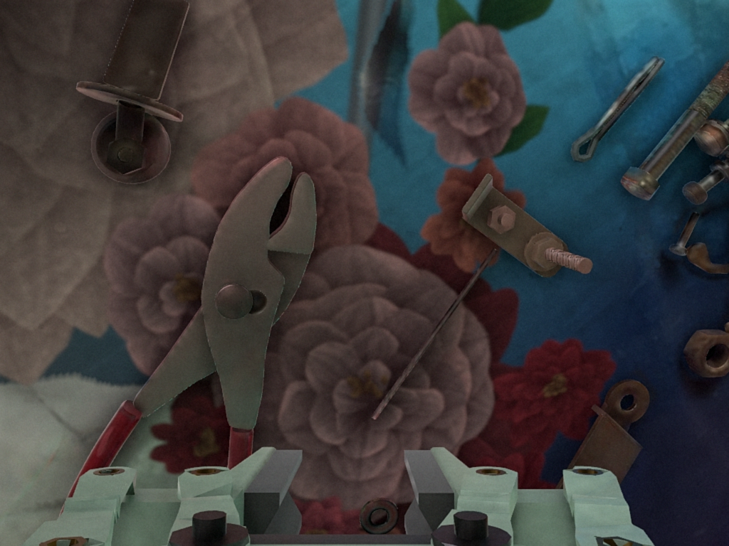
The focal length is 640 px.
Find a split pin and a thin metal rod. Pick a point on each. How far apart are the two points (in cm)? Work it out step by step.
Split pin: pixel (612, 117), depth ≈ 22.5 cm
Thin metal rod: pixel (395, 387), depth ≈ 23.2 cm
Gap in the image plane ≈ 12.3 cm
Depth gap = 23.2 − 22.5 = 0.7 cm
Total distance = √(gap in the image plane² + depth gap²) = √(12.3² + 0.7²) = 12.3 cm
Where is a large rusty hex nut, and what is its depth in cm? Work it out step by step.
Pixel: (701, 342)
Edge pixels: (706, 329), (706, 377)
Size in the image = 377 − 329 = 48 px
True size ≈ 1.9 cm
Depth = focal length × true size / size in the image = 640 × 1.9 / 48 = 25.3 cm
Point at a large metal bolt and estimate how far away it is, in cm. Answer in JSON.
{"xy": [641, 183], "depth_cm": 22.2}
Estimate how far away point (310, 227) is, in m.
0.209
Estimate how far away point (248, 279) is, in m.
0.208
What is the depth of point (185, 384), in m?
0.215
